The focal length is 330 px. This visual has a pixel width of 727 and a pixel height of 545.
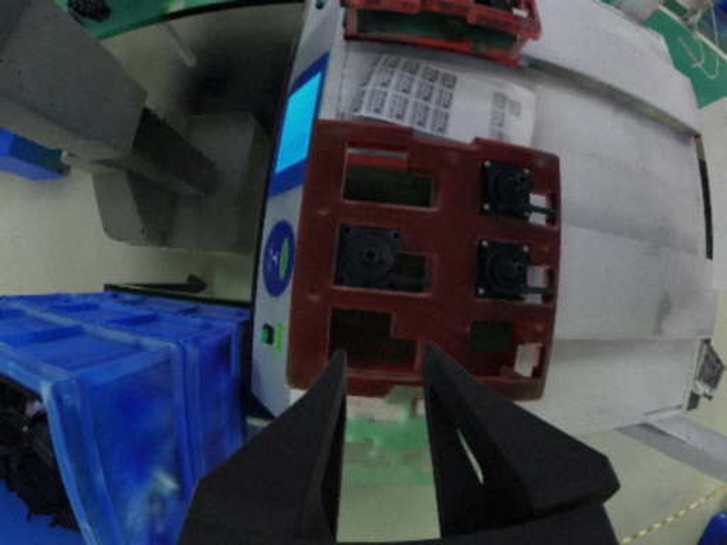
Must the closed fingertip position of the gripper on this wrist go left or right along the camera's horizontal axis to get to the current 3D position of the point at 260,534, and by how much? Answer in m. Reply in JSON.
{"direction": "left", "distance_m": 0.023}

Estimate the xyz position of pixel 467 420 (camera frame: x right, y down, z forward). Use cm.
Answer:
(2.3, 3.3, 6.6)

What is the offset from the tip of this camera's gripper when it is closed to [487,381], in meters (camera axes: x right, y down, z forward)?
(0.085, 0.050, 0.112)

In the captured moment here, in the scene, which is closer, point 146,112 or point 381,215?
point 381,215

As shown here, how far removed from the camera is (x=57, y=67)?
29.3cm

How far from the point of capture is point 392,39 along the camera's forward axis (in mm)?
297

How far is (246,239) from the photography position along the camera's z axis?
43.09 inches

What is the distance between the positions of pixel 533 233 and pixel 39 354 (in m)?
0.447

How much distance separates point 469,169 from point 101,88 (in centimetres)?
65.8

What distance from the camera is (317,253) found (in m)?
0.229

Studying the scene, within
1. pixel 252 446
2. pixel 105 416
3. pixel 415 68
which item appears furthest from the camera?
pixel 415 68

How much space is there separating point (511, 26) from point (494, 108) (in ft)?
0.315

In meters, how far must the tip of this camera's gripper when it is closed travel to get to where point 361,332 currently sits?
0.176

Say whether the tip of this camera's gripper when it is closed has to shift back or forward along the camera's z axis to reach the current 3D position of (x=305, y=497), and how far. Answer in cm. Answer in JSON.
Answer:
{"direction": "back", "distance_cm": 7.3}

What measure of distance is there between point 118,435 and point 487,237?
34.0 centimetres

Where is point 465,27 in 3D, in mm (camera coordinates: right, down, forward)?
(118, -284, 298)

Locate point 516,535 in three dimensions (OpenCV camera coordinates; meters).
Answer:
(0.022, 0.039, 0.034)

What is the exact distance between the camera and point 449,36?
0.977 ft

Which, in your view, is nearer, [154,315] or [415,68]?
[415,68]

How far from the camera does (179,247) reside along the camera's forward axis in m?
1.004

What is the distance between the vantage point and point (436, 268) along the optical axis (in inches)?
8.99

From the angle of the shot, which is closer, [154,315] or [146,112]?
[154,315]

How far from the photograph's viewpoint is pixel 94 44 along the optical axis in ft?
1.157

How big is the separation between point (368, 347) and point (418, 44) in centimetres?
32.2

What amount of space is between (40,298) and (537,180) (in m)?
0.802

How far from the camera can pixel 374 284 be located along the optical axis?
0.228 meters

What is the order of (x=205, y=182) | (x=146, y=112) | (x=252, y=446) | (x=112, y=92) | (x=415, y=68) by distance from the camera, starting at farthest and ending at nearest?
(x=205, y=182), (x=146, y=112), (x=112, y=92), (x=415, y=68), (x=252, y=446)
